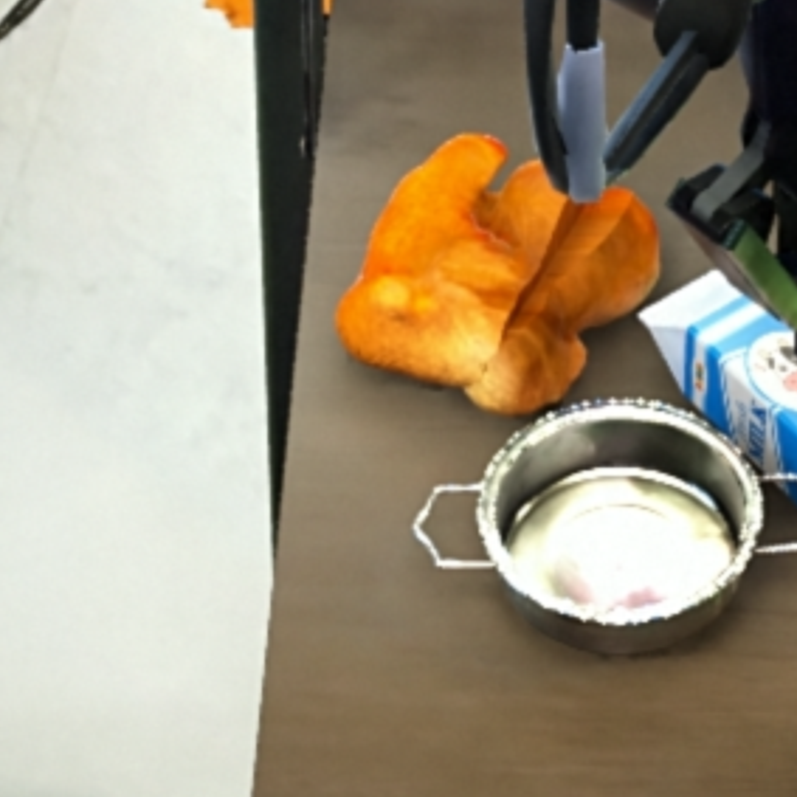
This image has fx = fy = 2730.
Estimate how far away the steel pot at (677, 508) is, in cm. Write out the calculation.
Actual size ≈ 9.8 cm
Edge pixels: (550, 636), (684, 412)
Apparent size = sqrt((684 - 550)^2 + (636 - 412)^2) = 261 px
Distance from the camera = focal length * actual size / apparent size = 2730 * 9.8 / 261 = 102.5 cm
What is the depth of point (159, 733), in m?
1.786
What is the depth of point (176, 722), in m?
1.791
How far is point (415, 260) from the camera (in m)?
1.020
